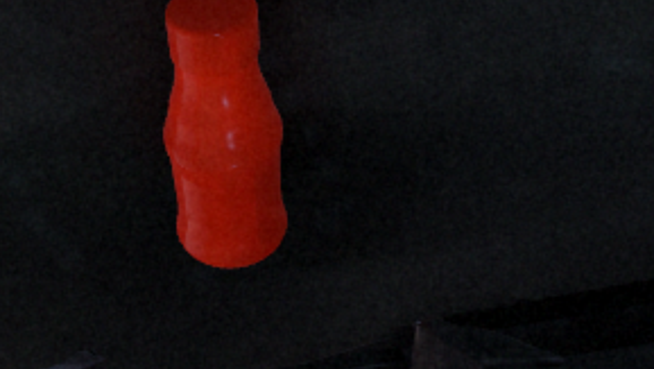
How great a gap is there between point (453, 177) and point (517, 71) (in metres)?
0.046

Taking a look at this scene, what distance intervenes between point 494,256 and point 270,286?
0.078 m

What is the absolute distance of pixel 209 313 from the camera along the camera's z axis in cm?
30.5

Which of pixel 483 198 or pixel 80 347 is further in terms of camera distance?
pixel 80 347

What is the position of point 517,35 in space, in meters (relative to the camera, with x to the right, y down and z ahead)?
(0.046, -0.037, 0.206)

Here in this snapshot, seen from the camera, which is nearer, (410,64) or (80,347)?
(410,64)

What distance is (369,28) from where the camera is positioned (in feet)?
0.648

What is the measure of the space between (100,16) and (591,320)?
206 mm

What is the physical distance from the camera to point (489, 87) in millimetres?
221

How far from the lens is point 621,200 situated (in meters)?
0.274

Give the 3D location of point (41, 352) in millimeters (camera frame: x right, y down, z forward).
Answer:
(-113, 67, 316)

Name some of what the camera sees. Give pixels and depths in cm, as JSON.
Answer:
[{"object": "red toy bottle", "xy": [243, 222], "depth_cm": 20.4}]

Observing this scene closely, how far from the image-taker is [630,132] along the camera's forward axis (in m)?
0.245

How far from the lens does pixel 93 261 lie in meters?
0.267

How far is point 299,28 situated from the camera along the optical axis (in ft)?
0.638

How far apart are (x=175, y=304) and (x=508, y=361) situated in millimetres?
194

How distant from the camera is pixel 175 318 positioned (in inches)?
12.01
